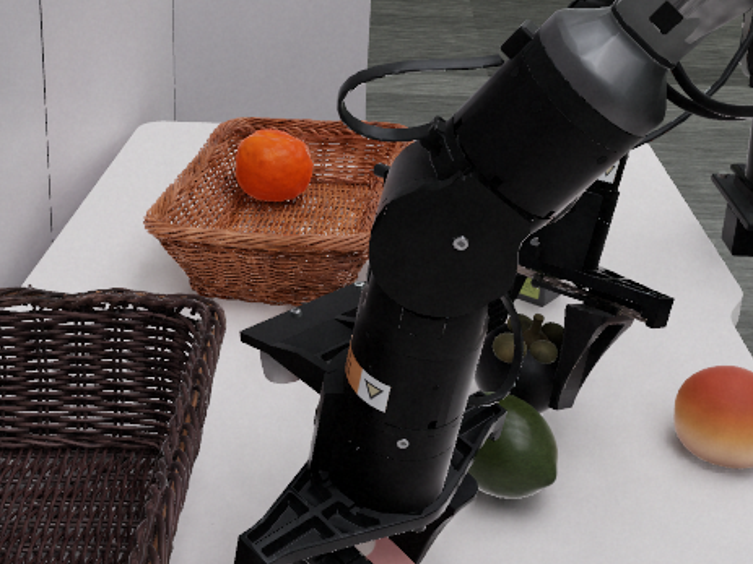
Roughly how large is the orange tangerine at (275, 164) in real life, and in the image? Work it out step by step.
Actual span: about 7.3 cm
Opposite edges: (236, 164), (313, 164)
Span in the image = 313 - 236 = 77 px
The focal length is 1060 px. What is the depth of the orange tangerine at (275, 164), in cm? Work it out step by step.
Distance from the camera = focal length * actual span / span in the image = 1060 * 7.3 / 77 = 100.5 cm
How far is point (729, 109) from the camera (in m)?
0.37
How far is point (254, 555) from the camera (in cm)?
45.2
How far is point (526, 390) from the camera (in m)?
0.67
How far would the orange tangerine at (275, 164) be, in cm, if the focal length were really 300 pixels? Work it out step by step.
Distance from the camera = focal length * actual span / span in the image = 300 * 7.3 / 77 = 28.4 cm
